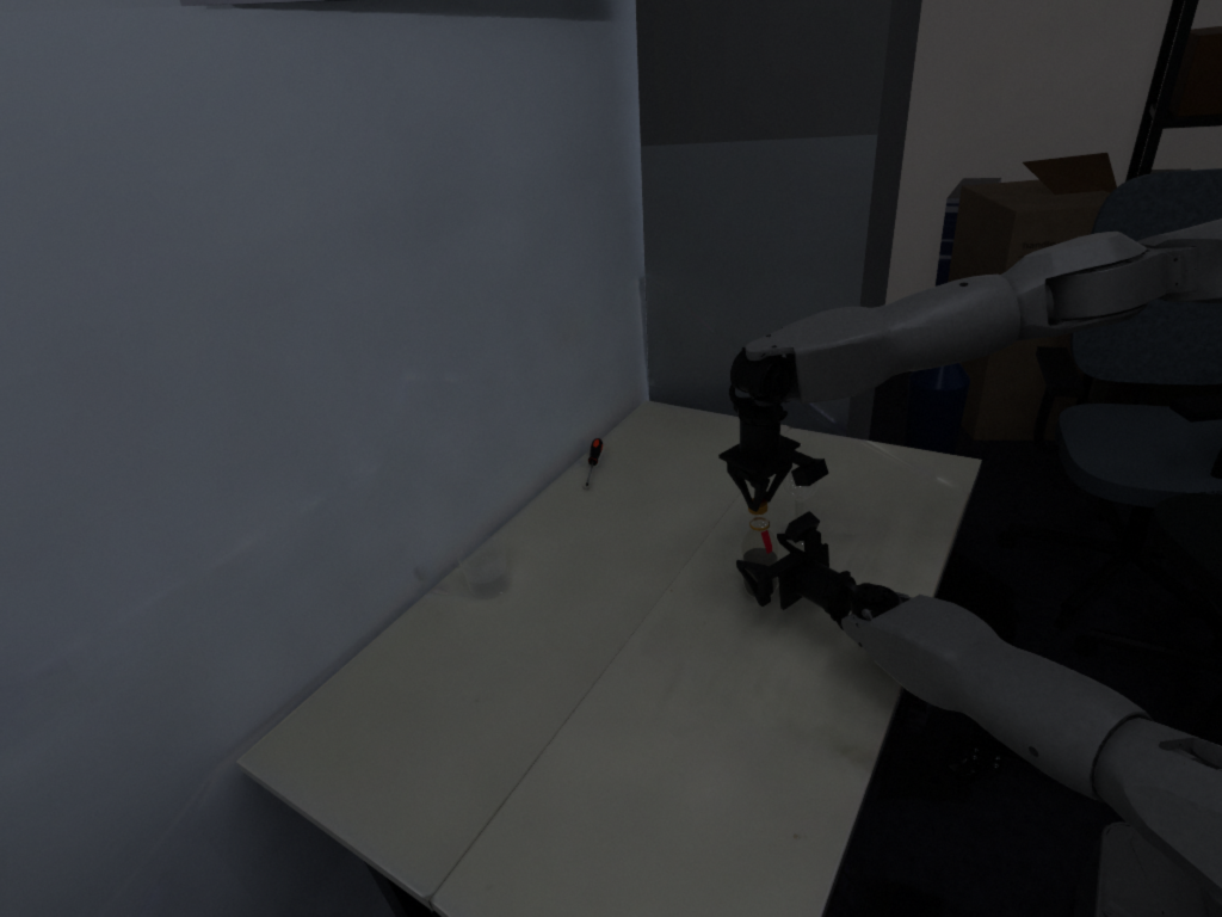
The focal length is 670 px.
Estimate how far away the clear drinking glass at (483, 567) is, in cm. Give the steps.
True span: about 11.0 cm
Endpoints: (478, 538), (490, 598)
Span in pixels = sqrt((490 - 478)^2 + (598 - 538)^2) = 61 px
Distance = focal length * true span / span in pixels = 670 * 11.0 / 61 = 120.8 cm
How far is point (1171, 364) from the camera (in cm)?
187.1
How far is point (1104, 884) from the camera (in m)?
1.138
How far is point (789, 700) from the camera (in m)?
0.941
